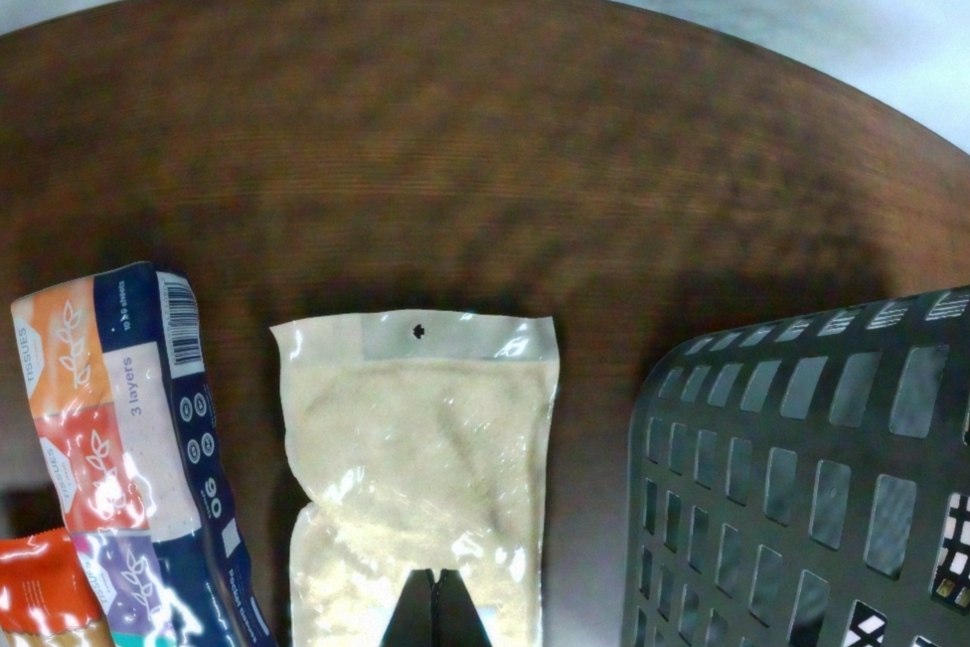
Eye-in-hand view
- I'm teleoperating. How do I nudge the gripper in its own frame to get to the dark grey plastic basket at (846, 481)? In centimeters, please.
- 28.8 centimeters to the right, then 10.1 centimeters down, then 16.1 centimeters forward
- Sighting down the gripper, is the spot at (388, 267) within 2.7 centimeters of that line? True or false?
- False
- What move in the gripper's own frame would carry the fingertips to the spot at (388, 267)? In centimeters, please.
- 2.7 centimeters to the left, then 3.2 centimeters up, then 17.8 centimeters forward
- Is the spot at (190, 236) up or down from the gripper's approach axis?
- Up
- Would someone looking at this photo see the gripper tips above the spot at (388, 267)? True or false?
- False
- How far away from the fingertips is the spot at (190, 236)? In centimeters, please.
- 21.8 centimeters
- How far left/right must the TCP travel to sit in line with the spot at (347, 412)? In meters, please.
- 0.042 meters to the left
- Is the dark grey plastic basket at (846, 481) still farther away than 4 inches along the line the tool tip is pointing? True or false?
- True
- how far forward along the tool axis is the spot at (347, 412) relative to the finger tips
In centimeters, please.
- 13.1 centimeters
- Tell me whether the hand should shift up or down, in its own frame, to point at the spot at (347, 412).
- Down
